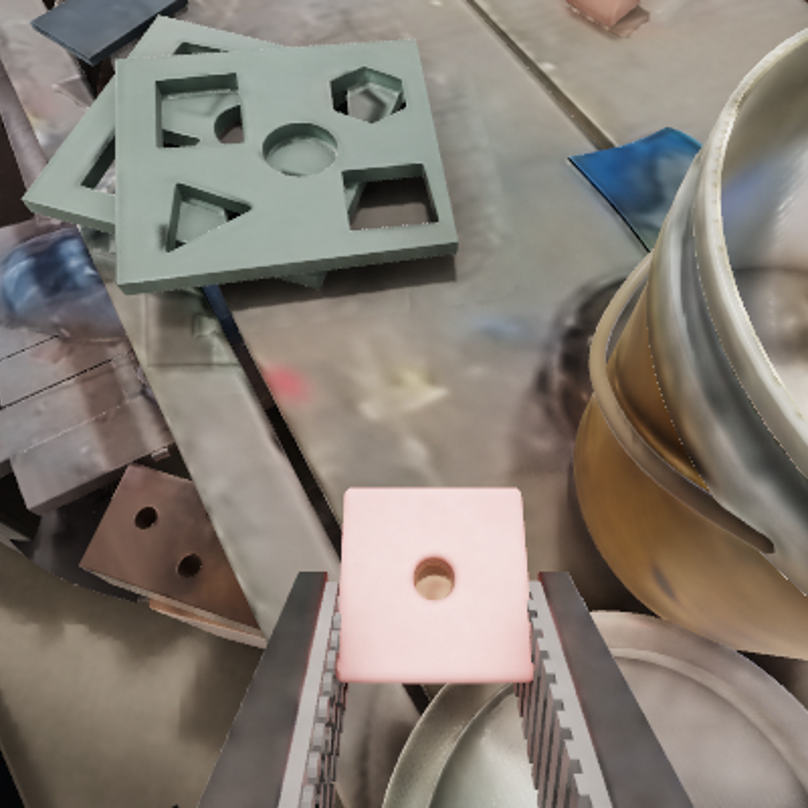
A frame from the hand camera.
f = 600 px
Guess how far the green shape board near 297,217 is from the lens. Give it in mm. About 220 mm.
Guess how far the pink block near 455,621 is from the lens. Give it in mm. About 91 mm.
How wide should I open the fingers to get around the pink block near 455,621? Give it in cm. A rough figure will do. About 3 cm across.
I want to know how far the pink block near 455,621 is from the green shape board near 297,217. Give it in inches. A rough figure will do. It comes to 7 in.
